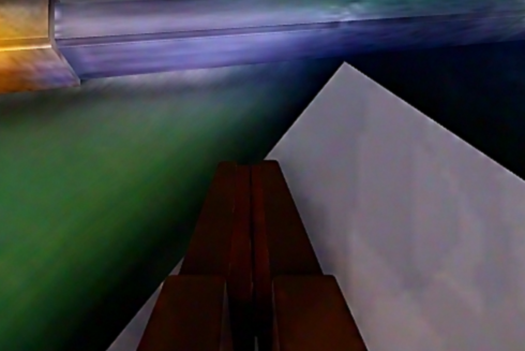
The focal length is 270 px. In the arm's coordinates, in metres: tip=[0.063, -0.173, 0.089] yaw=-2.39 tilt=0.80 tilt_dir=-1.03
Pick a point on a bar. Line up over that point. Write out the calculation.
Bar: at (63, 34)
Spot straight below the gripper: (243, 191)
Offset right in the picture: about -0.066 m
Offset up in the picture: about 0.063 m
Picture right, in the arm's axes = (cos(yaw), sin(yaw)) = (cos(-2.39), sin(-2.39)) = (-0.731, -0.683)
Picture up, in the arm's axes = (-sin(yaw), cos(yaw)) = (0.683, -0.731)
Move = offset right * picture right + offset up * picture up = -0.066 * (-0.731, -0.683) + 0.063 * (0.683, -0.731) = (0.091, -0.001) m
Goal = tip + move = (0.063, -0.173) + (0.091, -0.001) = (0.154, -0.174) m
Distance to move = sqrt(0.091^2 + (-0.001)^2) = 0.091 m
Lined up before the move (within 0.02 m)? 0.091 >= 0.02, so no
